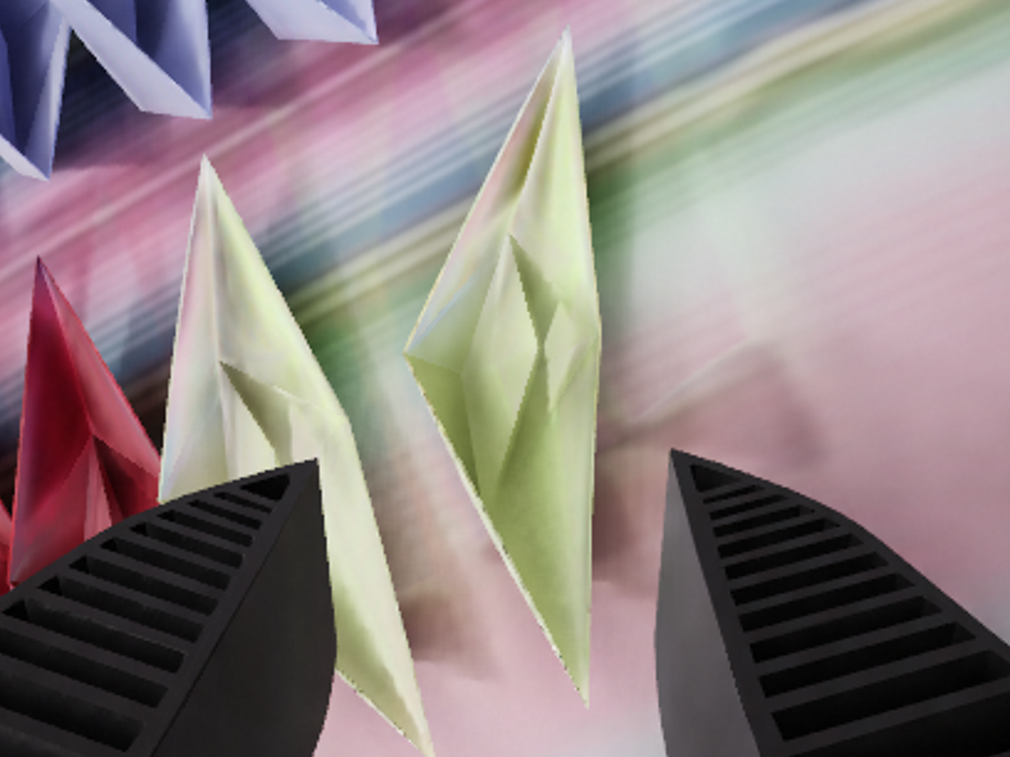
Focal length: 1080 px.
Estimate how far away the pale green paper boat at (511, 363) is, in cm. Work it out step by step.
Real span ≈ 2.7 cm
Opposite edges: (406, 360), (598, 366)
Span in pixels = √((598 - 406)² + (366 - 360)²) = 192 px
Distance from the camera = focal length · real span / span in pixels = 1080 · 2.7 / 192 = 15.2 cm
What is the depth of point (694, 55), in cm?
16.3
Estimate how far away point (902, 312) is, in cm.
15.5
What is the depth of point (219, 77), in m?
0.180
